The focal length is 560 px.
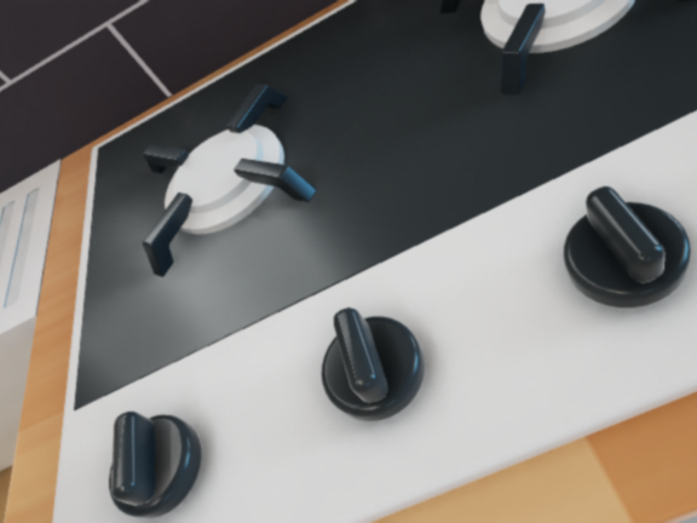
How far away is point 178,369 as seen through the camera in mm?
199

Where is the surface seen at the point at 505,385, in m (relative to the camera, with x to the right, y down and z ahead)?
(0.042, 0.033, 0.148)

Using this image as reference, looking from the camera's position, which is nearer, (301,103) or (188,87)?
(301,103)

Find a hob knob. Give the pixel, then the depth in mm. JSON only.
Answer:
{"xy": [598, 258], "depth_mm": 147}

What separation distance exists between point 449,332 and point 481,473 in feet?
0.132

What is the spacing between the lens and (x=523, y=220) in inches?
6.84

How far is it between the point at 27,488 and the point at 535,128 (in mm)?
226

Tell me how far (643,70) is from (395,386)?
13.5 cm

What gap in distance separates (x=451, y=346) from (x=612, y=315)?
4.4 cm

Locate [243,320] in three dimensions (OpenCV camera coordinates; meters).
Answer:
(-0.037, 0.021, 0.199)

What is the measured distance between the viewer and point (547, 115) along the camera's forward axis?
0.632 ft

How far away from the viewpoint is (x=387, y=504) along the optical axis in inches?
5.68

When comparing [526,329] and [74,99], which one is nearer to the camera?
[526,329]

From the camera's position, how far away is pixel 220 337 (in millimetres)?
199

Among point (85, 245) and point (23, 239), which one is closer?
point (85, 245)

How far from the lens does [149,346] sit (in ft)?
0.691

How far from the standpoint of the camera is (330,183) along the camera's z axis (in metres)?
0.219

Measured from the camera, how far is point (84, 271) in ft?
0.839
